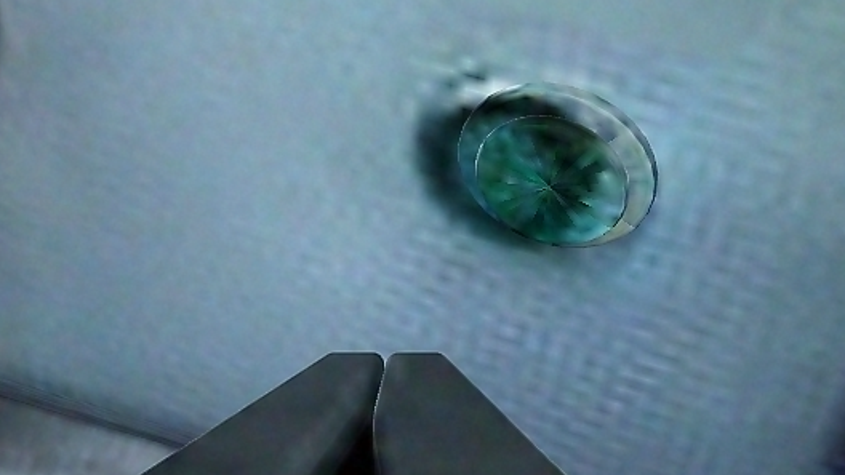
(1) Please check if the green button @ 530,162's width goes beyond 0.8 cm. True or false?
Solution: true
